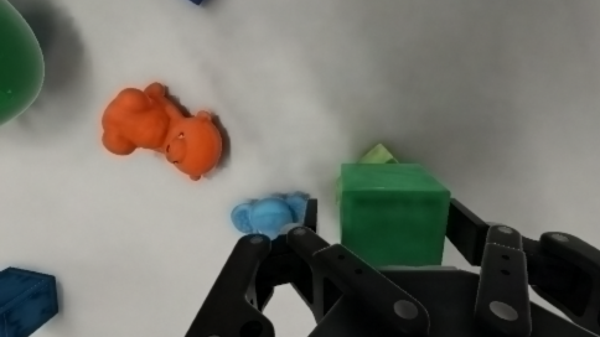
**Question:** How far does the arm still need to advance before the fingertips are even with the light green block @ (375, 157) in cm? Number only.
**Answer:** 4.7

**Question:** How far vertically does the surface at (127, 136) sit from the gripper's forward line, in the gripper's own frame in cm?
**Answer:** up 3.8

**Question:** Is the light green block @ (375, 157) within 0.98 centimetres of the gripper's line of approach? Yes or no?
**Answer:** No.

**Question:** How far is it from the fingertips to the orange toy @ (139, 122) in cm? Number only.
**Answer:** 18.7

**Question:** What move do the gripper fingers need, in their own frame, to reach the surface at (66, 302) in cm?
**Answer:** left 33.8, down 16.9, forward 8.5

**Question:** Which way is the surface at (127, 136) from the fingertips, left or right, and how far in cm?
**Answer:** left 18.7

**Question:** The surface at (127, 136): still ahead of the fingertips after they advance 7.1 centimetres in the direction they face? Yes or no?
**Answer:** No.

